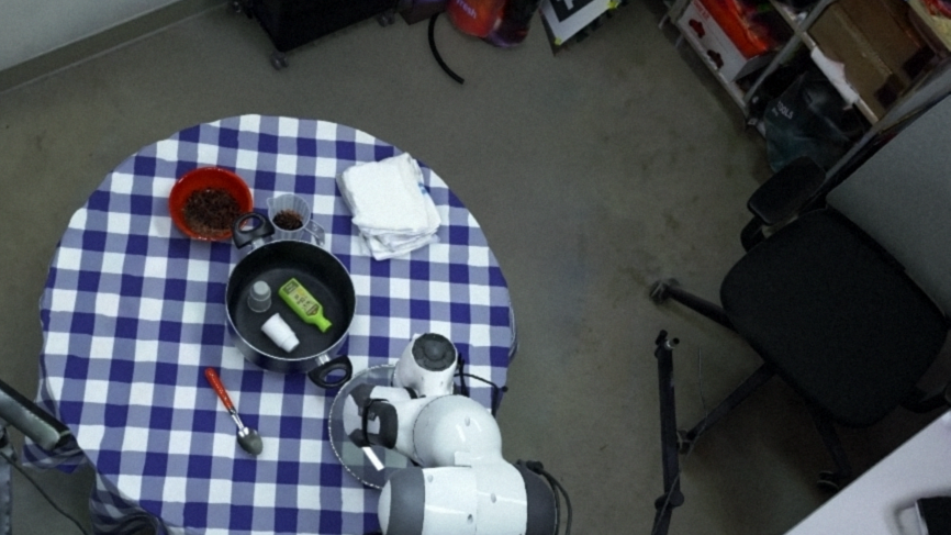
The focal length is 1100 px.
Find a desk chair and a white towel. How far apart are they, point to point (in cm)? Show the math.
Desk chair: at (839, 324), depth ≈ 264.1 cm
White towel: at (435, 221), depth ≈ 225.6 cm
Offset across the image ≈ 101.3 cm
Depth offset = 264.1 − 225.6 = 38.5 cm
Distance = √(offset across the image² + depth offset²) = √(101.3² + 38.5²) = 108.4 cm
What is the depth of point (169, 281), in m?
2.15
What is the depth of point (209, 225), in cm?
219.1
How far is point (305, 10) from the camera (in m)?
3.05
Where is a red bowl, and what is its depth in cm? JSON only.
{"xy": [208, 180], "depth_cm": 221.9}
